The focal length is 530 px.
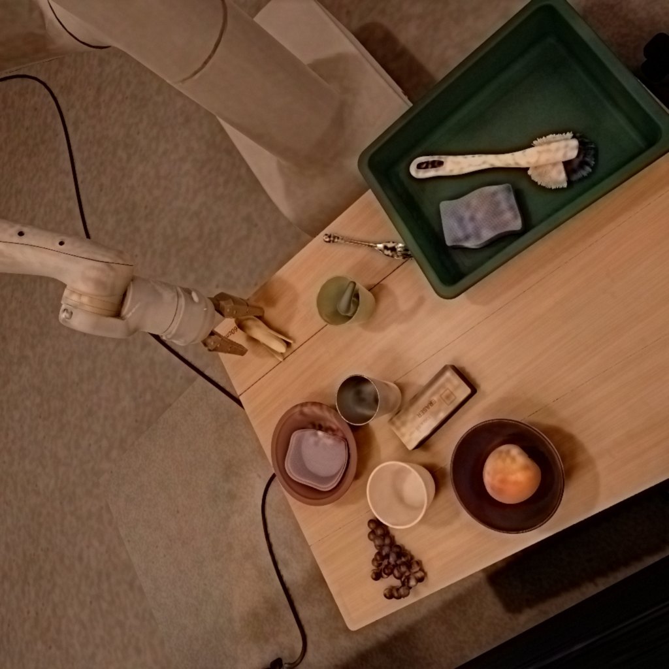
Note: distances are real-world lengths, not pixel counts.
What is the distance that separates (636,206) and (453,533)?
512 mm

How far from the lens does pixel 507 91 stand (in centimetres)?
78.0

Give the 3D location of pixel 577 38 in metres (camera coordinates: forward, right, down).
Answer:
(0.682, 0.311, -0.378)

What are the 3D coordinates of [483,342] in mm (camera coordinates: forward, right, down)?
(777, 216, 11)

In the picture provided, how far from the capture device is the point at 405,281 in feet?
2.78

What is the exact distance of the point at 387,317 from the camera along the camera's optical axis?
858 mm

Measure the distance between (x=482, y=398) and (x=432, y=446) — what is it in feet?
0.35

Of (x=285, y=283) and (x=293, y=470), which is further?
(x=285, y=283)

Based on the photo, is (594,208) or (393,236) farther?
(393,236)

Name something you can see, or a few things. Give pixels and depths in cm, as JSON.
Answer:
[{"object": "orange fruit", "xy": [520, 471], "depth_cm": 66.9}, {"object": "metal cup", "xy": [355, 398], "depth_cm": 81.2}, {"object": "block eraser", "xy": [417, 416], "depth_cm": 78.7}, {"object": "silver fork", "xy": [393, 251], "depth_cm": 85.7}, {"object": "brush", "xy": [566, 157], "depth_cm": 69.6}]

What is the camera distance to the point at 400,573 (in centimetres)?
78.9

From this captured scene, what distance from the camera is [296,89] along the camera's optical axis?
93.5 centimetres

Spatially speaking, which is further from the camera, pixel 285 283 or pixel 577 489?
pixel 285 283

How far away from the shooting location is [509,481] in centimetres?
67.0

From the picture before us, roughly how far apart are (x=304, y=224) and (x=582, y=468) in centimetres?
78.0

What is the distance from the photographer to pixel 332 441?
2.884 feet

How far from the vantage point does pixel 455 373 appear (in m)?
0.76

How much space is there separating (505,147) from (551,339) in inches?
11.26
